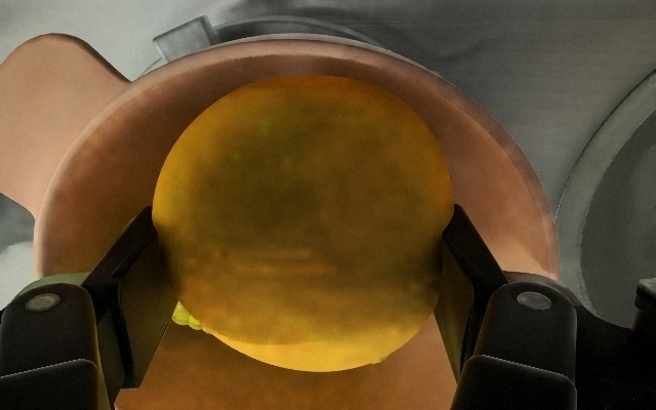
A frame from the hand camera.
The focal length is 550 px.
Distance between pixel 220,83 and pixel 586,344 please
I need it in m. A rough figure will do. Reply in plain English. Pixel 220,83 and pixel 586,344 sit about 0.11 metres from each other.
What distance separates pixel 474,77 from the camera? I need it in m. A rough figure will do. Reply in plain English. The image puts pixel 474,77 at a depth of 0.18 metres.
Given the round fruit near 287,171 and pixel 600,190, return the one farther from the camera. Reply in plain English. Of the round fruit near 287,171 and pixel 600,190, the one farther from the camera is pixel 600,190.
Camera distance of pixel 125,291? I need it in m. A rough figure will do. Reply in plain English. The z-distance from the camera to pixel 125,291 is 0.09 metres.
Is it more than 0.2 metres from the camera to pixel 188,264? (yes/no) no
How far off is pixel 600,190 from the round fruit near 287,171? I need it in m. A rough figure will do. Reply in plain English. Straight-line distance, the round fruit near 287,171 to pixel 600,190: 0.21 metres.
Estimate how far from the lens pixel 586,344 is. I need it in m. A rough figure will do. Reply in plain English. Pixel 586,344 appears at a camera distance of 0.08 metres.
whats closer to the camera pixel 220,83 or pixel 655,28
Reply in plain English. Checking pixel 220,83 against pixel 655,28, the one with less depth is pixel 220,83.
